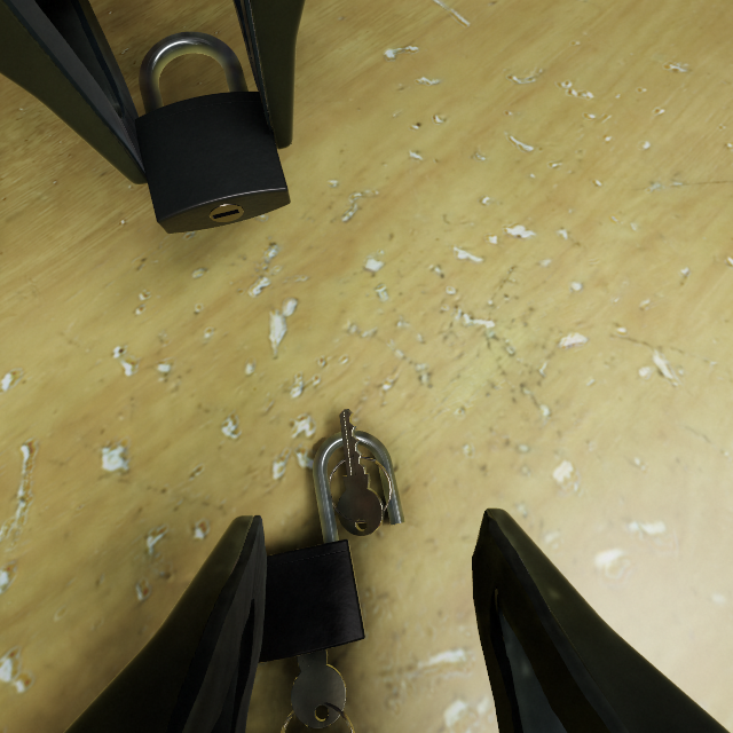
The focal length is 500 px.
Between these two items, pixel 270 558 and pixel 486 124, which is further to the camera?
pixel 486 124

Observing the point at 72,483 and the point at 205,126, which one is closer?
the point at 205,126

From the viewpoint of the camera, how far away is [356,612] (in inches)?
5.78

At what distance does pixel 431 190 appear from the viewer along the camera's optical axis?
8.35 inches

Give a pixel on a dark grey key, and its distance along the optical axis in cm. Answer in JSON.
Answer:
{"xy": [356, 507], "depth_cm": 16.3}

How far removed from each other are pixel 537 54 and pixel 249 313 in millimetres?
185

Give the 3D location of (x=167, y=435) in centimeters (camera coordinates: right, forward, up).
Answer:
(-7.0, 17.7, -2.4)

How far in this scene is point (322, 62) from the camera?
0.239 meters

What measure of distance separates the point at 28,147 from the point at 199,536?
0.191 meters

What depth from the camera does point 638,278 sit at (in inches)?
7.69

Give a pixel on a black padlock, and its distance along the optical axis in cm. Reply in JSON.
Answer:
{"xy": [223, 163], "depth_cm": 12.0}

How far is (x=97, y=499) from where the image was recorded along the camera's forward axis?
6.68 inches

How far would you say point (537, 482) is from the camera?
16.9 cm

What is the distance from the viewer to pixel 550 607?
0.073m

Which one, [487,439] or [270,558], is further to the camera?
[487,439]

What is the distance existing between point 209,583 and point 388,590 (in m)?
0.093

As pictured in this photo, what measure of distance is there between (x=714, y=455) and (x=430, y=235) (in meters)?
0.129

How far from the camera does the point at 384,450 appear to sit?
0.551ft

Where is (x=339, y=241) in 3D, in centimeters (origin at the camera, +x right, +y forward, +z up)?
(-1.1, 20.4, 5.1)
